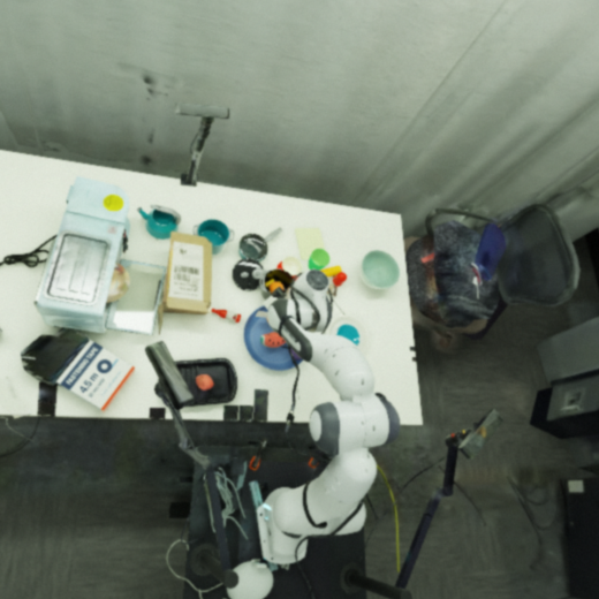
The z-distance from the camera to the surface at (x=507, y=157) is 2.3 metres.
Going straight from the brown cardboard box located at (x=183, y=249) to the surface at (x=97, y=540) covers 1.3 metres.
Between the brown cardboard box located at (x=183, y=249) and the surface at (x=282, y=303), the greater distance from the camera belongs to the brown cardboard box located at (x=183, y=249).
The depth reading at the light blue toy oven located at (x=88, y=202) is 1.6 metres.
